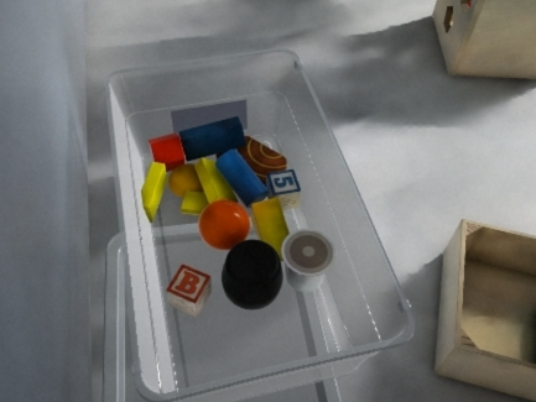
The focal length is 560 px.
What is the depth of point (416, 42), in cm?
80.6
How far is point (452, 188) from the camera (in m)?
0.635
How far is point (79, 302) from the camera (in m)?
0.482
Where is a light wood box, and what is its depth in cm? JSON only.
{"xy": [488, 345], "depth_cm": 51.3}
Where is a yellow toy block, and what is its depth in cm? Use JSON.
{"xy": [152, 187], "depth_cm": 56.8}
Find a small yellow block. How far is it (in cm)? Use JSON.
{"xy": [196, 201], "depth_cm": 57.6}
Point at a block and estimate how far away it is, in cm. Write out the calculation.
Location: (188, 290)
Opposite edges: (179, 309), (198, 271)
Span in pixels = √((198 − 179)² + (309 − 271)²) = 42 px
Actual span ≈ 4.0 cm
Distance = focal length × actual span ÷ span in pixels = 560 × 4.0 ÷ 42 = 53.3 cm
